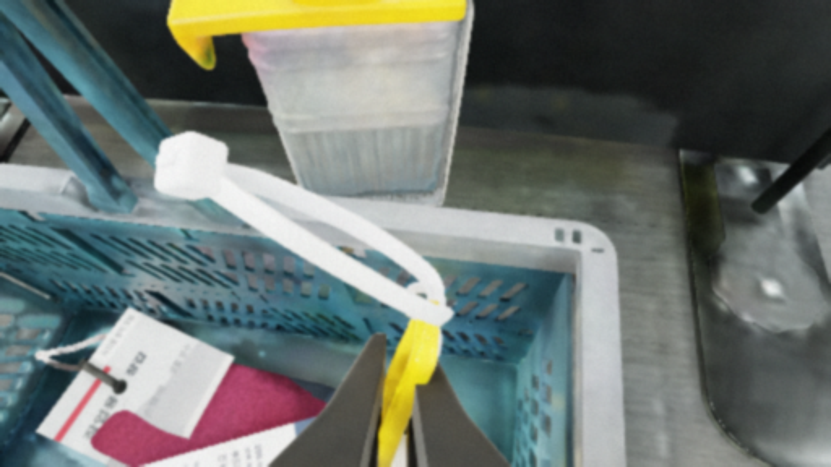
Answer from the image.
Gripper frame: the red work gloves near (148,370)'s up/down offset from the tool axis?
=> The vertical component of the red work gloves near (148,370)'s offset from the gripper axis, in the wrist image, is 11.5 cm down.
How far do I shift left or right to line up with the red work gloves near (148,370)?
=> I need to move sideways to line up with the red work gloves near (148,370), and the move is 14.3 cm to the left.
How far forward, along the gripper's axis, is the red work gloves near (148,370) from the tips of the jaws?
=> In the pointing direction, the distance still to close between the jaws and the red work gloves near (148,370) is 10.1 cm.
